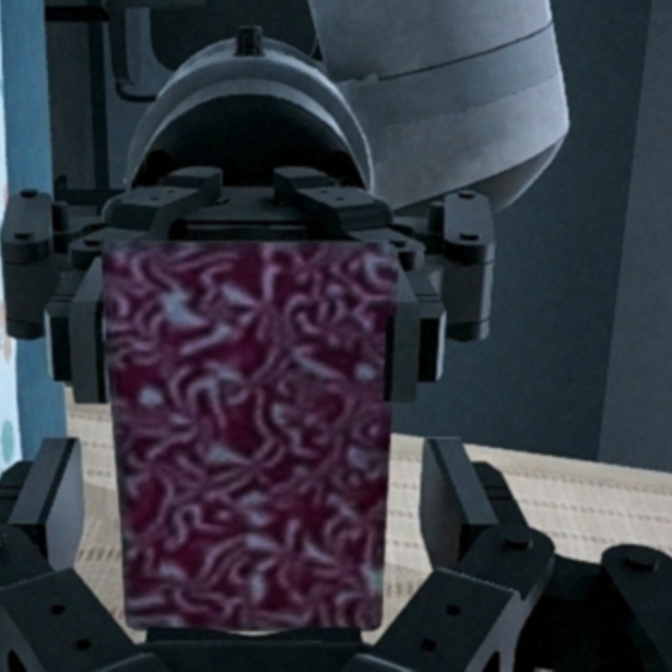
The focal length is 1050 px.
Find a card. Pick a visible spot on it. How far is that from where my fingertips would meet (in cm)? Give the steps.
Where the fingertips would meet: at (251, 476), depth: about 21.7 cm
Card: at (284, 400), depth: about 21.1 cm
Ahead = object depth - fingertip depth = 21.1 - 21.7 = -0.6 cm
Right of the fingertips: about 0.7 cm
Down from the fingertips: about -1.6 cm
Straight-line distance = sqrt(ahead^2 + right^2 + down^2) = sqrt((-0.6)^2 + 0.7^2 + (-1.6)^2) = 1.8 cm
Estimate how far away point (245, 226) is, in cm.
27.1
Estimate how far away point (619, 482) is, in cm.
119.3
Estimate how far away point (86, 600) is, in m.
0.147
